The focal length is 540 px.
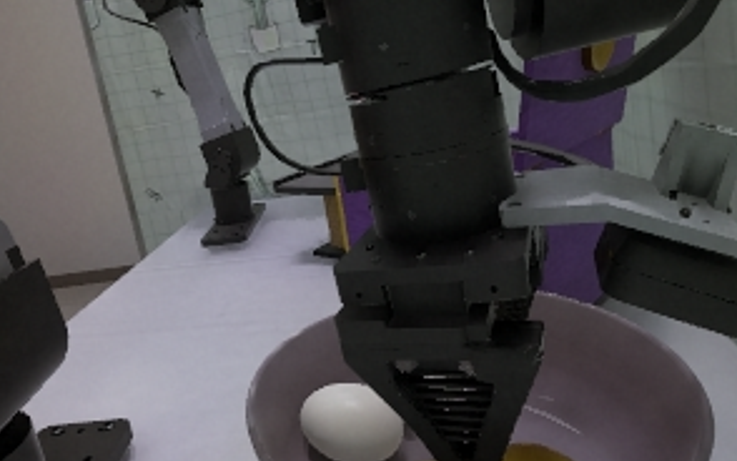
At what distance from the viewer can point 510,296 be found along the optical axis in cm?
17.6

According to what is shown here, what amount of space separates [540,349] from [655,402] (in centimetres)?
15.1

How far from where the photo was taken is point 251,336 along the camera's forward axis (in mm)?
504

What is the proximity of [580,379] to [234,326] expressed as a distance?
0.32 meters

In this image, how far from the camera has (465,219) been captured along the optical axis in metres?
0.20

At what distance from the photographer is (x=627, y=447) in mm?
307

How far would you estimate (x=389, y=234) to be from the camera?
21.1 centimetres

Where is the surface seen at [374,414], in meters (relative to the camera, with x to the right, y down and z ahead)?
(0.001, 0.101, 0.306)

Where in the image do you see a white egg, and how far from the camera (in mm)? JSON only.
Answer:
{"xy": [344, 434], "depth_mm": 302}

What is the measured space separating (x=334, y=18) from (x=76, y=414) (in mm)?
382

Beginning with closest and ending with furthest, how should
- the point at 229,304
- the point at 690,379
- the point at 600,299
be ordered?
the point at 690,379 < the point at 600,299 < the point at 229,304

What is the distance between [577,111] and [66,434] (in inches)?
16.24

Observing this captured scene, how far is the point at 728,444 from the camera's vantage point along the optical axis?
0.33 m

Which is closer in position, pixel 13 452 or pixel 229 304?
pixel 13 452

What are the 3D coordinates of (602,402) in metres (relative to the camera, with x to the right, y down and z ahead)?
(0.128, 0.096, 0.330)

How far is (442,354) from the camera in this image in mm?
184

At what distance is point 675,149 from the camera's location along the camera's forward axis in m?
0.20

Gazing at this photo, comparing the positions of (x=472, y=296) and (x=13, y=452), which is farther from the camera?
(x=13, y=452)
